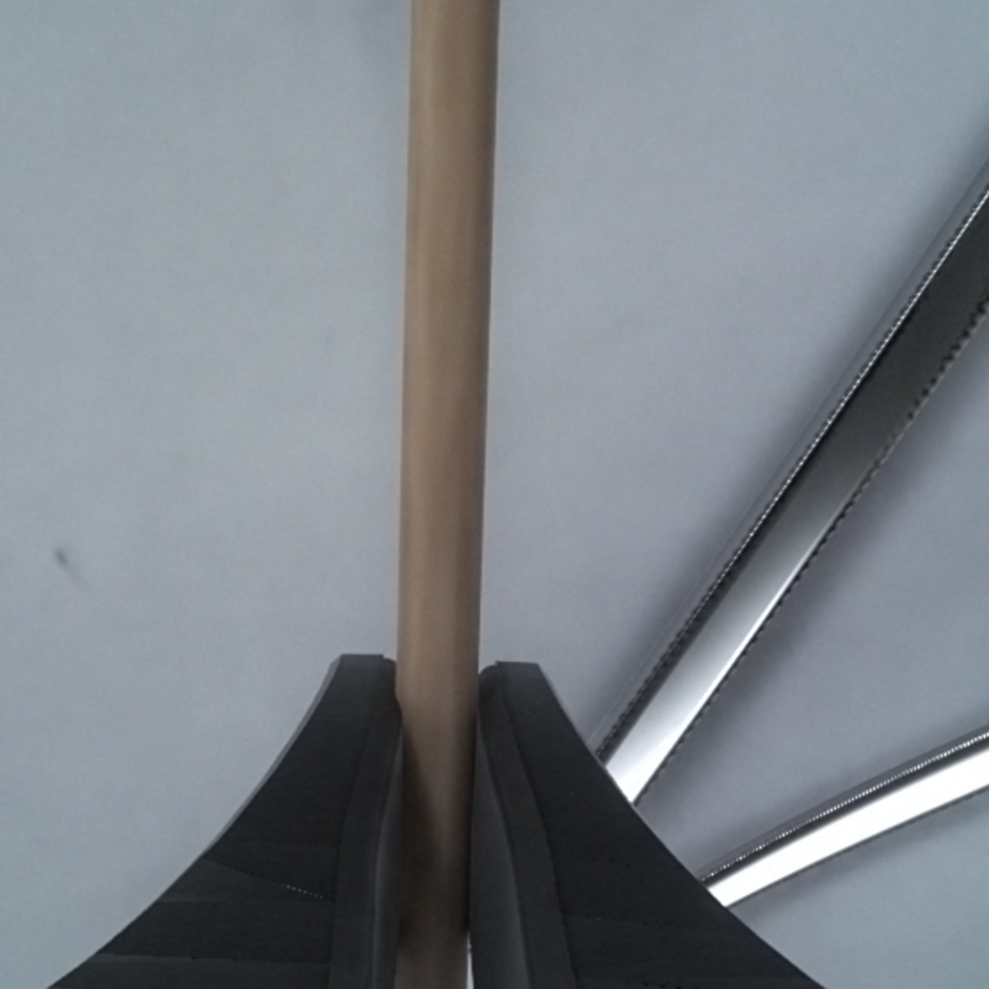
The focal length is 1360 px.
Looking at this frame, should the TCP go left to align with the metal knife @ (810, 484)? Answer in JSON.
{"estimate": false}
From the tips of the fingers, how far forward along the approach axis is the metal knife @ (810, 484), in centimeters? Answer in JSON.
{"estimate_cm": 4.1}
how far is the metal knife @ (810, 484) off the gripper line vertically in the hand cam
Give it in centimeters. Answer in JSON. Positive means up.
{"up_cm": 0.8}
